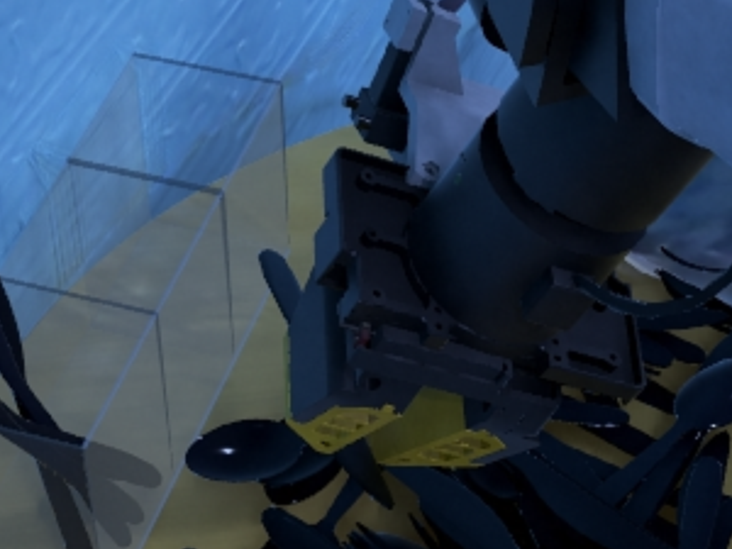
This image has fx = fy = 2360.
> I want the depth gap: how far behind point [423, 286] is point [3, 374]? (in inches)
about 8.6 inches
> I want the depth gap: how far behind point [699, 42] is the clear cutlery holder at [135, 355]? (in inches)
about 14.4 inches
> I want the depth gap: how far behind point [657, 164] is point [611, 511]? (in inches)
about 11.3 inches
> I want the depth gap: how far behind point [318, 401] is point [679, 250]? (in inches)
about 12.8 inches
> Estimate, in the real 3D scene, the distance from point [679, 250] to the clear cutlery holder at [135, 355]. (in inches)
about 10.7 inches
